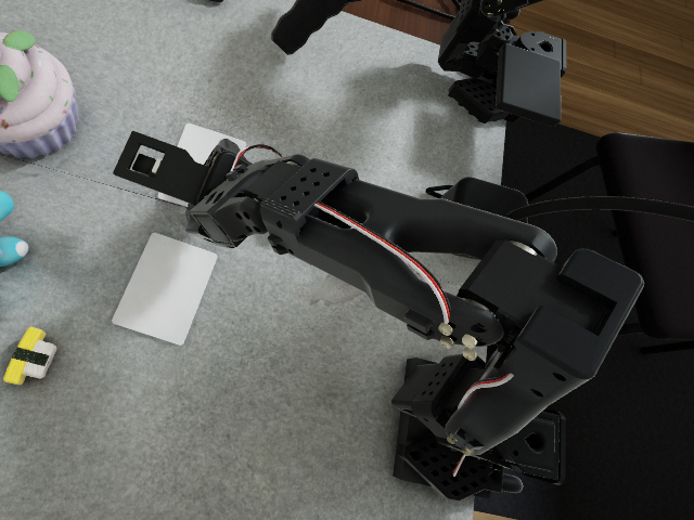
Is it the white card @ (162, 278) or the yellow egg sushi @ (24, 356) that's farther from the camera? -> white card
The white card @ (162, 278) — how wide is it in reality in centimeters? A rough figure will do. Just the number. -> 6
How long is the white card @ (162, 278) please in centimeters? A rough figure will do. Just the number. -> 9
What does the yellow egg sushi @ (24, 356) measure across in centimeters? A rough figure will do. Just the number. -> 3
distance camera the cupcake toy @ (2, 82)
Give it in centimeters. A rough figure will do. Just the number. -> 32
